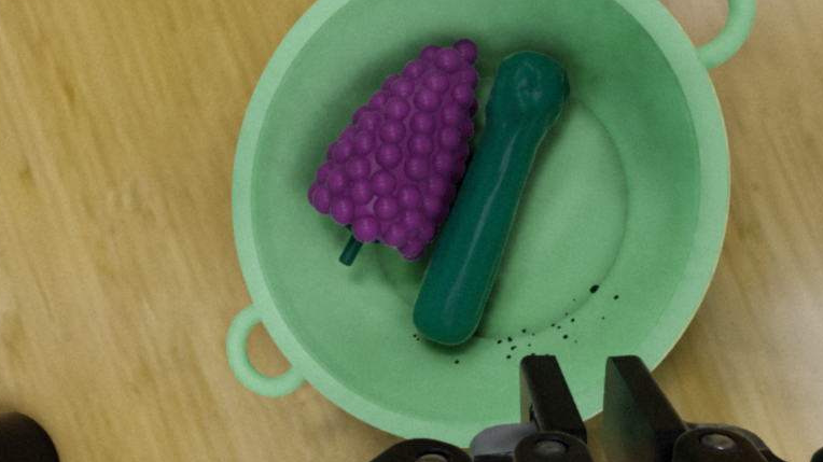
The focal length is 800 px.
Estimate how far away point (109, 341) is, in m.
0.363
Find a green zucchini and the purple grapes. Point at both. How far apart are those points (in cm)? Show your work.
Green zucchini: at (519, 112), depth ~ 26.3 cm
Purple grapes: at (415, 144), depth ~ 26.9 cm
Gap across the image ~ 3.6 cm
Depth gap = 26.9 - 26.3 = 0.6 cm
Straight-line distance = sqrt(gap across the image**2 + depth gap**2) = sqrt(3.6**2 + 0.6**2) = 3.6 cm
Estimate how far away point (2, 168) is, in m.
0.374
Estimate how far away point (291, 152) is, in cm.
28.5
